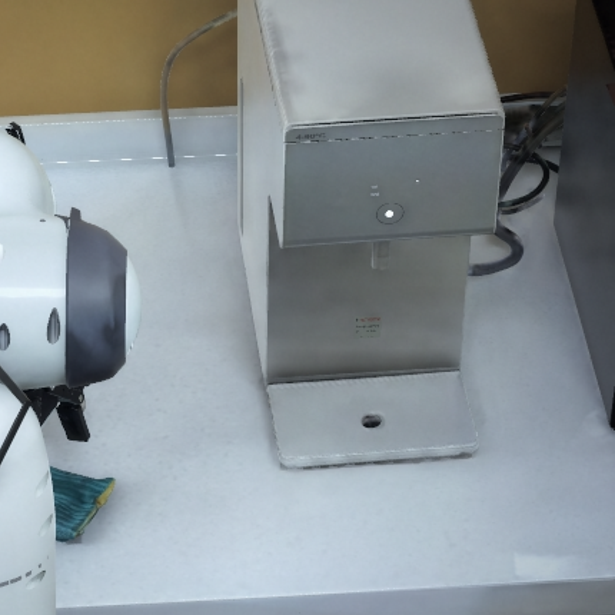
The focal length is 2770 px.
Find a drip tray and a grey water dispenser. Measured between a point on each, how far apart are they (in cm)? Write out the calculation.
Drip tray: pixel (345, 405), depth ~ 250.2 cm
Grey water dispenser: pixel (315, 226), depth ~ 228.8 cm
Difference across the image ~ 15.8 cm
Depth difference = 250.2 - 228.8 = 21.4 cm
Distance = sqrt(difference across the image**2 + depth difference**2) = sqrt(15.8**2 + 21.4**2) = 26.6 cm
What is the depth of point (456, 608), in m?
2.386
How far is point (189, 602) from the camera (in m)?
2.363
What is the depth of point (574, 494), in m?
2.449
